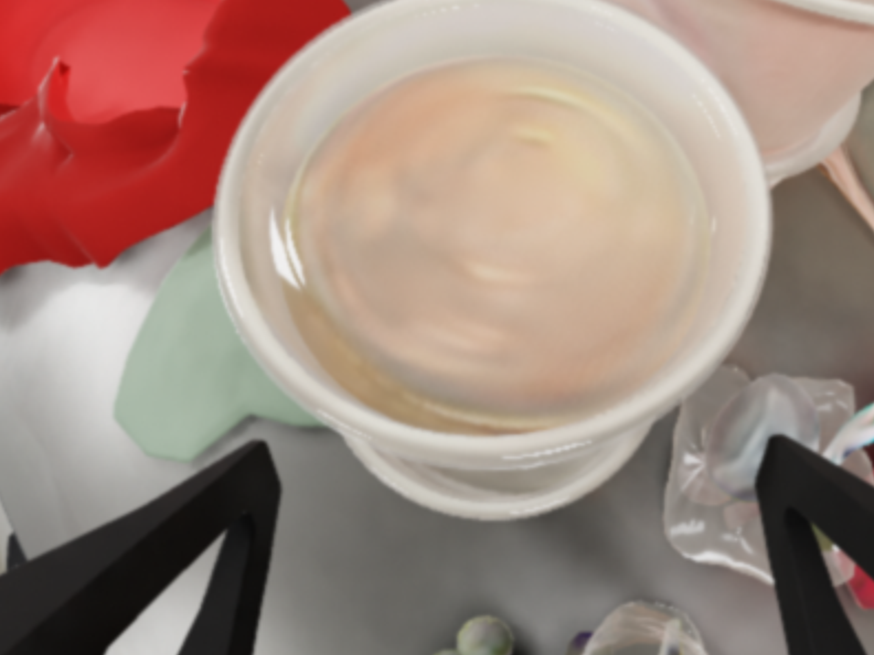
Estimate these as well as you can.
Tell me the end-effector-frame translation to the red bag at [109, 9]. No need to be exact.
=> left 0.29 meters, up 0.12 meters, forward 0.31 meters
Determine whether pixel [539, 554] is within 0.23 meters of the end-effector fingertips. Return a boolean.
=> true
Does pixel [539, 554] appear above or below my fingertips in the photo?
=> below
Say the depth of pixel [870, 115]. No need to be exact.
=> 0.23 meters
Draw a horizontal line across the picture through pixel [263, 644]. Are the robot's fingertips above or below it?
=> above
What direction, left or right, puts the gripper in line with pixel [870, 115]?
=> right
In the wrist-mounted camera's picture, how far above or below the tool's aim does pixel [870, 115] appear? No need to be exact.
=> up 0.05 meters
